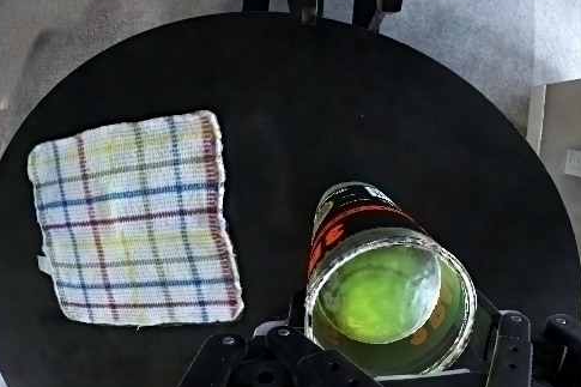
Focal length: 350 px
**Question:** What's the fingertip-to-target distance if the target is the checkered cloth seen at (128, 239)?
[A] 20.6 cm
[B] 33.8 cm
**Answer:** B

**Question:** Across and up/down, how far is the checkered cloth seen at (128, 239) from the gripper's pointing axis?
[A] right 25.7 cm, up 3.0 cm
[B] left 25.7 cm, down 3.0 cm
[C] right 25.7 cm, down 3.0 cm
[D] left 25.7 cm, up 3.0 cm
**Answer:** B

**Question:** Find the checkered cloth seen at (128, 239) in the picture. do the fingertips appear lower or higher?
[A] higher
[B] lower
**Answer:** B

